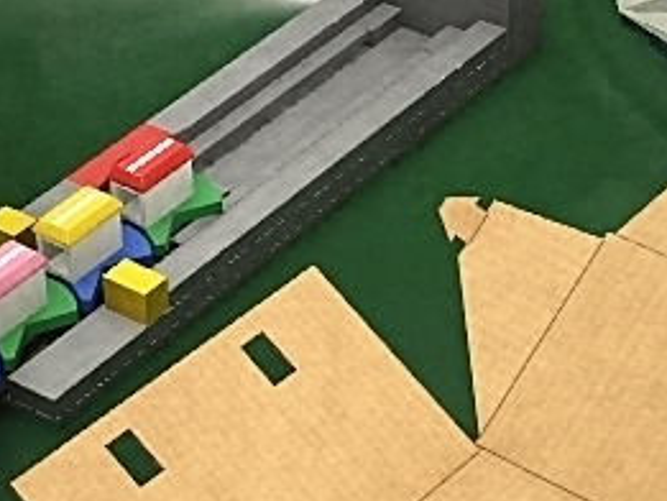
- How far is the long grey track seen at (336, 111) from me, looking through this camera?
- The image puts the long grey track seen at (336, 111) at a depth of 1.104 m.
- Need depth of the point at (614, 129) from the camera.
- The scene depth at the point at (614, 129) is 1.101 m.
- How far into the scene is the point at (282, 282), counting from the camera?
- The image puts the point at (282, 282) at a depth of 1.013 m.
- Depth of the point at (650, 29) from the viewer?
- Looking through the camera, the point at (650, 29) is about 1.151 m away.
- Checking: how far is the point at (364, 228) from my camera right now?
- The distance from the camera to the point at (364, 228) is 1.042 m.
